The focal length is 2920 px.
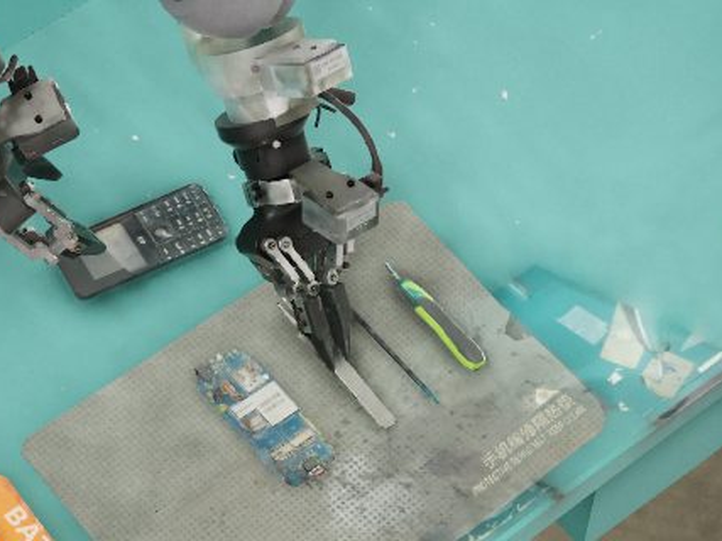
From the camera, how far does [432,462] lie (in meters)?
2.08

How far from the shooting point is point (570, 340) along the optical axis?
7.037ft

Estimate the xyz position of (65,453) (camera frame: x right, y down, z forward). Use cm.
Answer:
(-21.0, 13.0, 207.3)

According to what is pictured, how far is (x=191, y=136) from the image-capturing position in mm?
2232

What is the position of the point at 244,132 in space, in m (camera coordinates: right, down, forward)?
(-0.080, -0.095, 2.015)

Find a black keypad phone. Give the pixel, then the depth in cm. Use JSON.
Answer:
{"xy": [136, 254], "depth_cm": 215.1}

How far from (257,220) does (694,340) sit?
0.34 metres

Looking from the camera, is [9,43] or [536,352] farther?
[9,43]

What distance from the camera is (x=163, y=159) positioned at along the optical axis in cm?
221.8

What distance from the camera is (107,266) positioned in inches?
84.40

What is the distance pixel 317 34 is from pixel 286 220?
28.4cm

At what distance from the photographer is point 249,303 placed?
214.9cm

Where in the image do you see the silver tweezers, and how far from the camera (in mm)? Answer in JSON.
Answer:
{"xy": [376, 408], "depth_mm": 2093}

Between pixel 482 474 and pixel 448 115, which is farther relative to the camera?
pixel 448 115

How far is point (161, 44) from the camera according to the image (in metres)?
2.28

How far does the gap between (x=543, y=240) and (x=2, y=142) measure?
0.45 metres

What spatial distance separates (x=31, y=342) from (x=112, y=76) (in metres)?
0.25

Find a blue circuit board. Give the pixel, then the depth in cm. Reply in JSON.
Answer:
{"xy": [257, 398], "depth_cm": 210.0}

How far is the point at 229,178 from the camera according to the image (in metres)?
2.21
